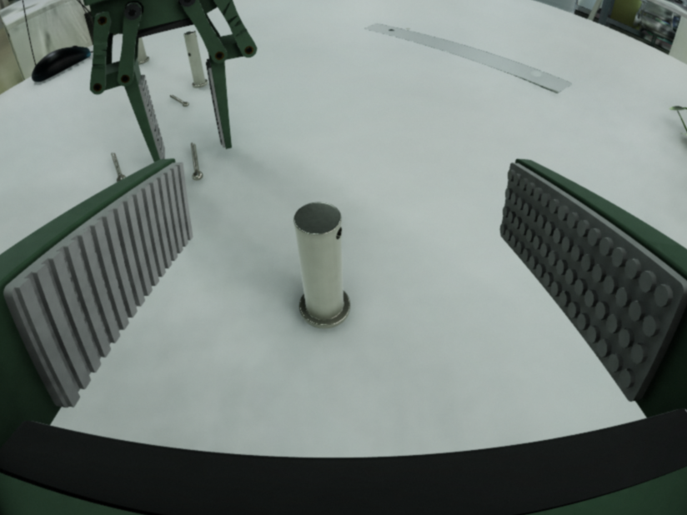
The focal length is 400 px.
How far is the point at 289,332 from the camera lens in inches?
7.96

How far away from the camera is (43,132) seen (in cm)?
37.0

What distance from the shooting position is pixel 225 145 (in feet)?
0.954

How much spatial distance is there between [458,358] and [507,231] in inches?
4.18

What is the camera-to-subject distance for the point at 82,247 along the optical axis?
56 millimetres

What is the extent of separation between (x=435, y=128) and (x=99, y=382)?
0.312 meters

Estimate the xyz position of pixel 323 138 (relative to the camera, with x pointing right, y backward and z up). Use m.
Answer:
(-0.016, -0.320, 0.097)

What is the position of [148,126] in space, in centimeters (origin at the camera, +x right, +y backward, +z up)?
(-13.9, -25.4, 9.4)

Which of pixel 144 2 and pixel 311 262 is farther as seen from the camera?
pixel 144 2

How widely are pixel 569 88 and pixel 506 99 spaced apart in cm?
12.0

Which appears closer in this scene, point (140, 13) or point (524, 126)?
point (140, 13)

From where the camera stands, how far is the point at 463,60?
1.464 feet

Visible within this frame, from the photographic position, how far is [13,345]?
4.1 cm

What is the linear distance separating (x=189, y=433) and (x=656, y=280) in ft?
0.604

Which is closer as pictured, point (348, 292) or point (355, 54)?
point (348, 292)

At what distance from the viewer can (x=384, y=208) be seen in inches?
10.34

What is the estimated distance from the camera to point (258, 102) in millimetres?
368
